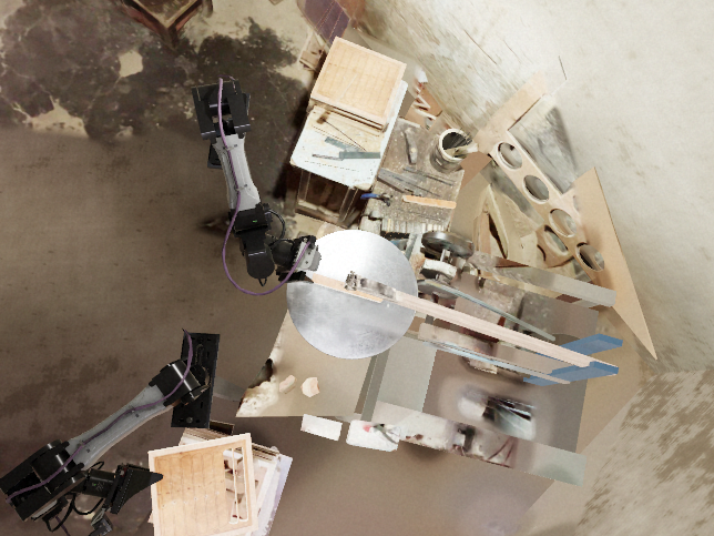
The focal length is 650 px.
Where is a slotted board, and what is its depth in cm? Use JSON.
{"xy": [202, 497], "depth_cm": 156.2}
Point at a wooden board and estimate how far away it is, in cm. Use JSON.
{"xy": [370, 88], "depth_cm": 199.0}
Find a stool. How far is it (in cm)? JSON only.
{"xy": [308, 141], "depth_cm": 204.8}
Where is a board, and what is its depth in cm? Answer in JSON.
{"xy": [259, 466], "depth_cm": 164.7}
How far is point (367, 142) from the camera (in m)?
2.094
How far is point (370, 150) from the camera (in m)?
2.090
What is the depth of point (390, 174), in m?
2.119
